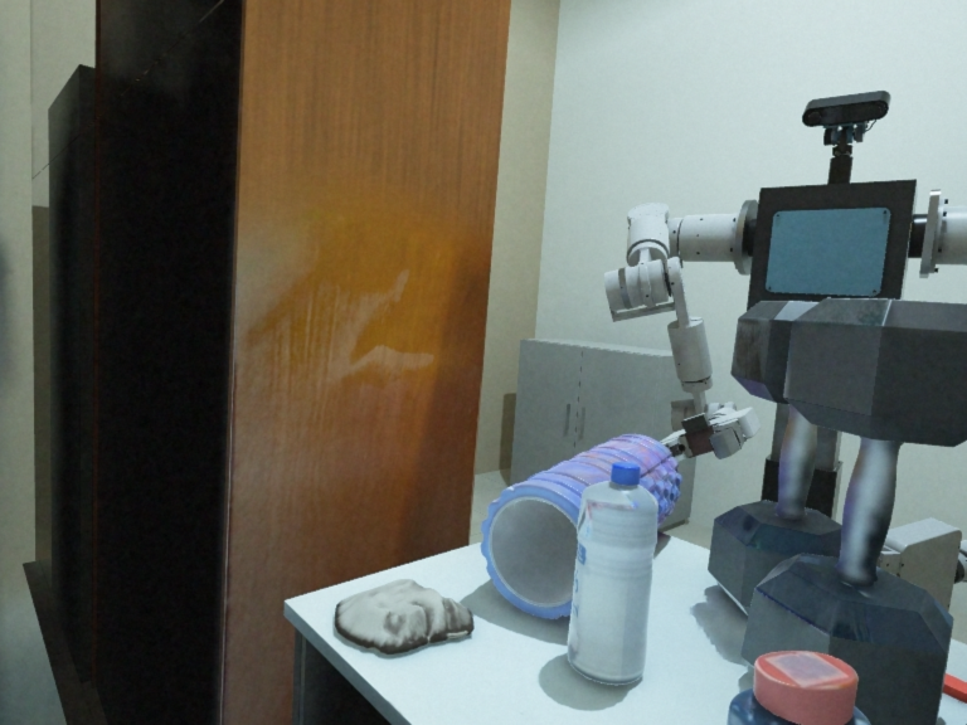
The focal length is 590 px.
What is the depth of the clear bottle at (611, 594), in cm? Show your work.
Physical size: about 16.4 cm
Edges: (604, 683), (620, 484)
Size in the image = sqrt((620 - 604)^2 + (683 - 484)^2) = 200 px
Distance from the camera = focal length * physical size / size in the image = 590 * 16.4 / 200 = 48.4 cm
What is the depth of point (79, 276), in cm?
148.8
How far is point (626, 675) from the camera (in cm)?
49.2
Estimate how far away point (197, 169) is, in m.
0.849
